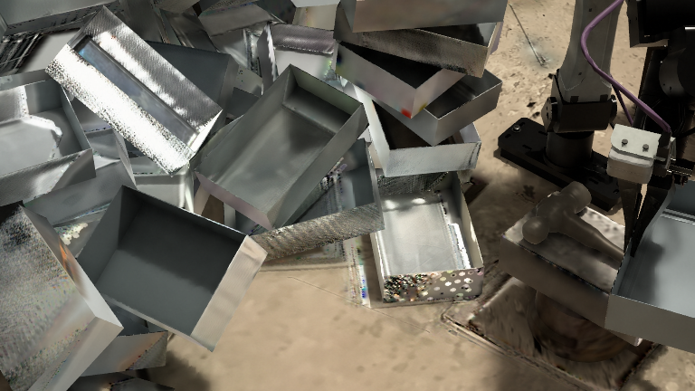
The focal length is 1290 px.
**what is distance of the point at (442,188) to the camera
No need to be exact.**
1.8 m

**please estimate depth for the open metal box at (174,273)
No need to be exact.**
1.5 m

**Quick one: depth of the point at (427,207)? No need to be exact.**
1.8 m

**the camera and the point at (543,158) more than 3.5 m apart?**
No

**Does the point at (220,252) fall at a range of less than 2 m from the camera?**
Yes

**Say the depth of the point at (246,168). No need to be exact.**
1.7 m

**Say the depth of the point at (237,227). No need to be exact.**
1.7 m

